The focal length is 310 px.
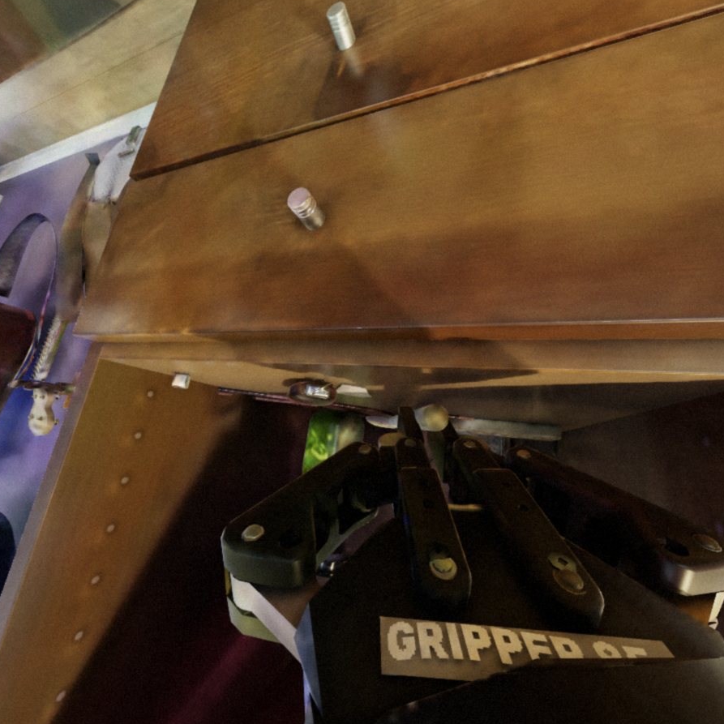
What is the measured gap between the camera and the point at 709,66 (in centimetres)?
10.4

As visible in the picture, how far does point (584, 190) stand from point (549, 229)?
0.019 metres

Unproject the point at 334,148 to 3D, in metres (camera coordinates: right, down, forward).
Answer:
(-0.014, -0.115, 0.165)

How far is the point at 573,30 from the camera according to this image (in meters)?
0.128

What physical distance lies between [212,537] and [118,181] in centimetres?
107.7

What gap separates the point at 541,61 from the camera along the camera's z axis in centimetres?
13.2

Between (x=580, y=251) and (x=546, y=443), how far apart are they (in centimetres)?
31.4

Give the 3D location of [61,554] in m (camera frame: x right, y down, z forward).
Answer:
(-0.190, 0.121, 0.205)

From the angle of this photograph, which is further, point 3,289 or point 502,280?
point 3,289

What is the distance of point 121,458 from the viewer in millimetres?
235

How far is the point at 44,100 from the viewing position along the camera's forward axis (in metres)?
1.233

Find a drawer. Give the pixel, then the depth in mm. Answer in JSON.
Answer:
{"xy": [298, 237], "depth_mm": 157}

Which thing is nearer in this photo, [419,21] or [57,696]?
[419,21]

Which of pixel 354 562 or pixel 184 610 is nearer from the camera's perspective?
pixel 354 562

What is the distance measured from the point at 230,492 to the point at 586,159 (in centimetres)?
37.8

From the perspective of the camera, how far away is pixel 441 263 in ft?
0.405

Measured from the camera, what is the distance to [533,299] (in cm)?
10.7

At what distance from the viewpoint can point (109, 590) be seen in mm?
231
